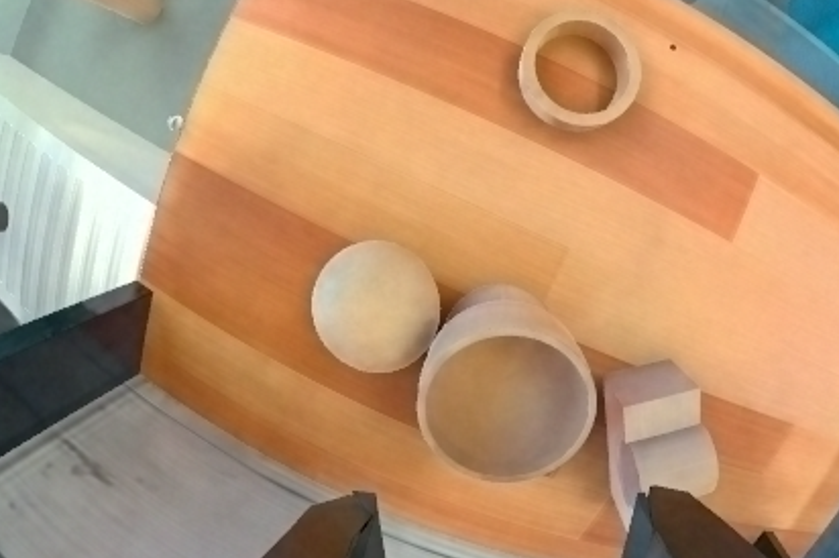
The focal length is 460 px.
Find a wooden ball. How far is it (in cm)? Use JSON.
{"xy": [357, 290], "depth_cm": 12.2}
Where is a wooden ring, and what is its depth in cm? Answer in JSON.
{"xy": [585, 25], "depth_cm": 14.5}
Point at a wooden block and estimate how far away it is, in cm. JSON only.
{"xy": [664, 400], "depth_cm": 13.7}
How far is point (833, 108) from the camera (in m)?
0.158
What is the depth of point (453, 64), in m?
0.158
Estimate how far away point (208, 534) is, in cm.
11.3
